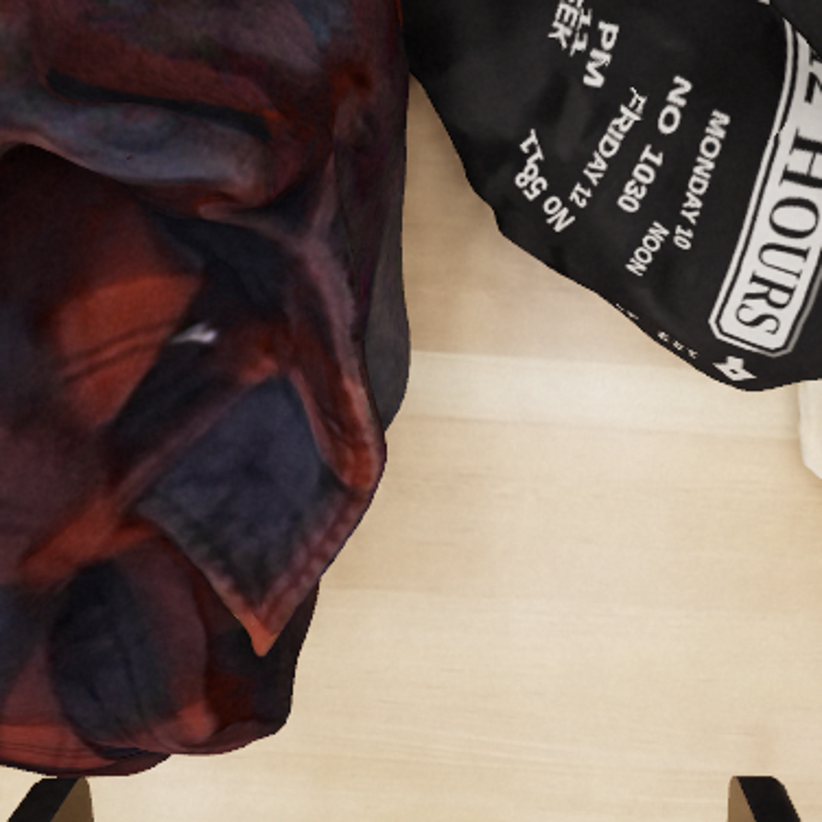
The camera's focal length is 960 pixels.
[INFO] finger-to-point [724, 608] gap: 29.8 cm
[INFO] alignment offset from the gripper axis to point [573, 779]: 5.3 cm to the right, then 18.3 cm down
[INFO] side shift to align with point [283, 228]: 4.0 cm to the left
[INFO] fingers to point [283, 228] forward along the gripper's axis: 12.1 cm
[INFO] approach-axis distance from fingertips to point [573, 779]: 25.6 cm
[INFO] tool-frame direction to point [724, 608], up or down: down
